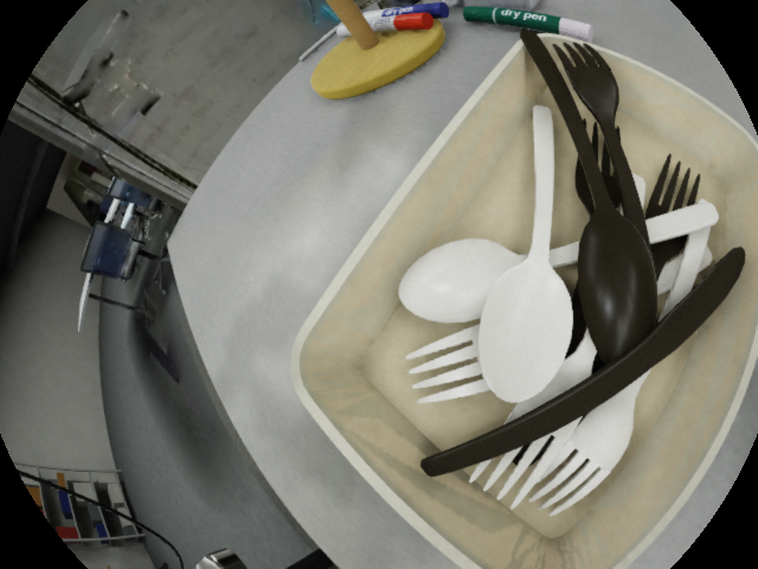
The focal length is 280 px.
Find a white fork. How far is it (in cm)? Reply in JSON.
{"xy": [608, 429], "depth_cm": 6.6}
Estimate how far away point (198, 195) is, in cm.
30.2
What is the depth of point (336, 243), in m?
0.160
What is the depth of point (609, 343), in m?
0.067
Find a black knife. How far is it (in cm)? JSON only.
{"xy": [685, 317], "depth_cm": 5.3}
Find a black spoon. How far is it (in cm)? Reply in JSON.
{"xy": [614, 313], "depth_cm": 6.6}
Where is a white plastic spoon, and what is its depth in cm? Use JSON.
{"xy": [430, 292], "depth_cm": 10.3}
